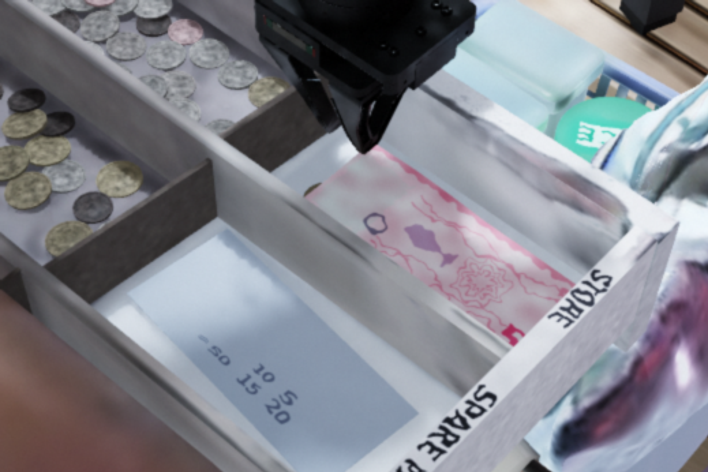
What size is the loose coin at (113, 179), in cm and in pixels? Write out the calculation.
Real size ≈ 2.6 cm
Opposite edges: (95, 179), (143, 179)
Apparent size = 143 − 95 = 48 px
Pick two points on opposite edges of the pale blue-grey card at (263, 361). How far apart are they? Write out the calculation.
Real size ≈ 6.4 cm
Opposite edges: (226, 398), (314, 313)
Apparent size = √((314 − 226)² + (398 − 313)²) = 122 px
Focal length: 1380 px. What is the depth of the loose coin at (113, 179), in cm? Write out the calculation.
Depth = focal length × real size ÷ apparent size = 1380 × 2.6 ÷ 48 = 74.8 cm
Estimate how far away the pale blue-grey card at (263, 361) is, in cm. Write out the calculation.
Depth = focal length × real size ÷ apparent size = 1380 × 6.4 ÷ 122 = 72.4 cm
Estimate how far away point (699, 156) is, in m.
0.862
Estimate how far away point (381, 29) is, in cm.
64.1
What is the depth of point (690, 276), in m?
0.800
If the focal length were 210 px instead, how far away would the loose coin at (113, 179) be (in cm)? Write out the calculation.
Depth = focal length × real size ÷ apparent size = 210 × 2.6 ÷ 48 = 11.4 cm
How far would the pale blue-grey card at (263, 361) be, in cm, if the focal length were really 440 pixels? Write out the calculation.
Depth = focal length × real size ÷ apparent size = 440 × 6.4 ÷ 122 = 23.1 cm
